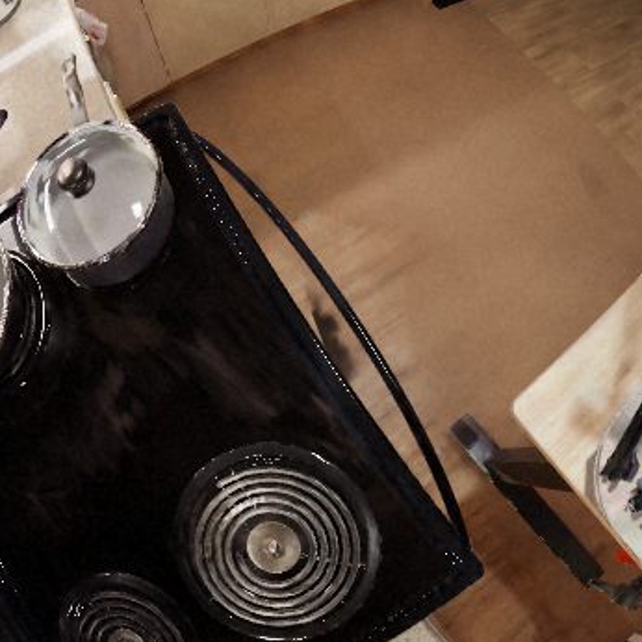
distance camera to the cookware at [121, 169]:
0.547 m.
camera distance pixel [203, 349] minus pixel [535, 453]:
-0.370 m.
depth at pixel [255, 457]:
0.574 m.
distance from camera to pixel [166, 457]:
0.581 m.
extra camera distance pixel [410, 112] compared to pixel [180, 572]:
1.198 m.
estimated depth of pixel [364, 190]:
1.666 m.
